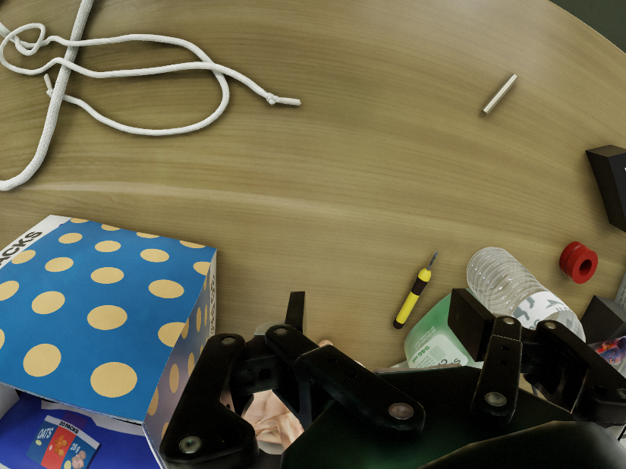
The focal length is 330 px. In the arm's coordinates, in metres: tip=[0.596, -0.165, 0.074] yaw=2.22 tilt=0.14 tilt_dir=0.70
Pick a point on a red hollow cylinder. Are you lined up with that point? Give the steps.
Red hollow cylinder: pixel (576, 262)
Going straight down, the gripper lands at: (346, 207)
Offset right in the picture: about 0.287 m
Offset up in the picture: about -0.045 m
Picture right, in the arm's axes = (cos(yaw), sin(yaw)) = (cos(2.22), sin(2.22)) = (-0.605, 0.797)
Picture up, in the arm's axes = (-sin(yaw), cos(yaw)) = (-0.797, -0.605)
Move = offset right * picture right + offset up * picture up = 0.287 * (-0.605, 0.797) + (-0.045) * (-0.797, -0.605) = (-0.138, 0.256) m
Goal = tip + move = (0.596, -0.165) + (-0.138, 0.256) = (0.458, 0.091) m
Distance to move = sqrt((-0.138)^2 + 0.256^2) = 0.291 m
Lined up (within 0.02 m)? 0.291 >= 0.02, so no
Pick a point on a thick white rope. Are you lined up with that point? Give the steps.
Thick white rope: pixel (64, 73)
Going straight down, the gripper lands at: (346, 207)
Offset right in the picture: about -0.286 m
Offset up in the picture: about 0.169 m
Picture right, in the arm's axes = (cos(yaw), sin(yaw)) = (cos(2.22), sin(2.22)) = (-0.605, 0.797)
Picture up, in the arm's axes = (-sin(yaw), cos(yaw)) = (-0.797, -0.605)
Move = offset right * picture right + offset up * picture up = -0.286 * (-0.605, 0.797) + 0.169 * (-0.797, -0.605) = (0.038, -0.330) m
Goal = tip + move = (0.596, -0.165) + (0.038, -0.330) = (0.634, -0.495) m
Distance to move = sqrt(0.038^2 + (-0.330)^2) = 0.332 m
Lined up (within 0.02 m)? 0.332 >= 0.02, so no
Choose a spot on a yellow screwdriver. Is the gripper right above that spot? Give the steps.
Yellow screwdriver: pixel (413, 296)
Going straight down, the gripper lands at: (346, 207)
Offset right in the picture: about 0.078 m
Offset up in the picture: about -0.097 m
Picture right, in the arm's axes = (cos(yaw), sin(yaw)) = (cos(2.22), sin(2.22)) = (-0.605, 0.797)
Picture up, in the arm's axes = (-sin(yaw), cos(yaw)) = (-0.797, -0.605)
Move = offset right * picture right + offset up * picture up = 0.078 * (-0.605, 0.797) + (-0.097) * (-0.797, -0.605) = (0.030, 0.121) m
Goal = tip + move = (0.596, -0.165) + (0.030, 0.121) = (0.626, -0.044) m
Distance to move = sqrt(0.030^2 + 0.121^2) = 0.125 m
Lined up (within 0.02 m)? 0.125 >= 0.02, so no
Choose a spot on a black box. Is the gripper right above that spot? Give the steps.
Black box: pixel (621, 203)
Going straight down, the gripper lands at: (346, 207)
Offset right in the picture: about 0.335 m
Offset up in the picture: about 0.039 m
Picture right, in the arm's axes = (cos(yaw), sin(yaw)) = (cos(2.22), sin(2.22)) = (-0.605, 0.797)
Picture up, in the arm's axes = (-sin(yaw), cos(yaw)) = (-0.797, -0.605)
Move = offset right * picture right + offset up * picture up = 0.335 * (-0.605, 0.797) + 0.039 * (-0.797, -0.605) = (-0.234, 0.243) m
Goal = tip + move = (0.596, -0.165) + (-0.234, 0.243) = (0.362, 0.078) m
Distance to move = sqrt((-0.234)^2 + 0.243^2) = 0.337 m
Lined up (within 0.02 m)? 0.337 >= 0.02, so no
